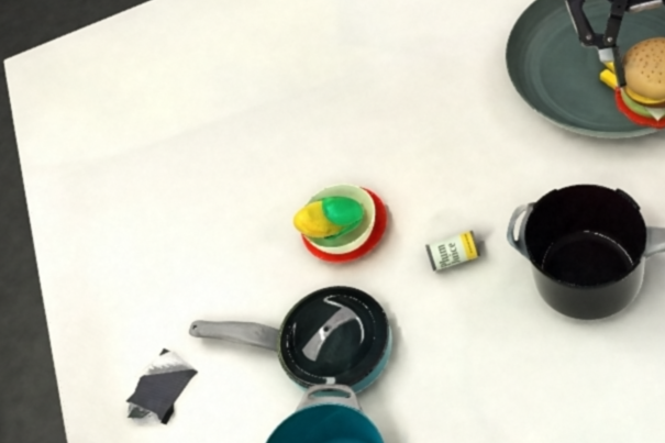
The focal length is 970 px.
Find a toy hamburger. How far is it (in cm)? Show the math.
Position in the image: (647, 88)
Edge pixels: (659, 37), (659, 128)
Size in pixels = 128 - 37 = 91 px
Actual size ≈ 8.3 cm
Depth = focal length * actual size / size in pixels = 970 * 8.3 / 91 = 88.5 cm
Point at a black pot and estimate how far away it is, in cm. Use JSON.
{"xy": [585, 240], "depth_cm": 100.7}
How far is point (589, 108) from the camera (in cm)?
110.8
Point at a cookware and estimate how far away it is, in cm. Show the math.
Position in the image: (347, 328)
Edge pixels: (277, 339), (387, 333)
Size in pixels = sqrt((387 - 277)^2 + (339 - 333)^2) = 110 px
Actual size ≈ 11.2 cm
Depth = focal length * actual size / size in pixels = 970 * 11.2 / 110 = 98.8 cm
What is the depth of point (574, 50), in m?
1.167
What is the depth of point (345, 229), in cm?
103.0
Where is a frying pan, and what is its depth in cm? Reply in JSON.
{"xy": [211, 329], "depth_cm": 99.7}
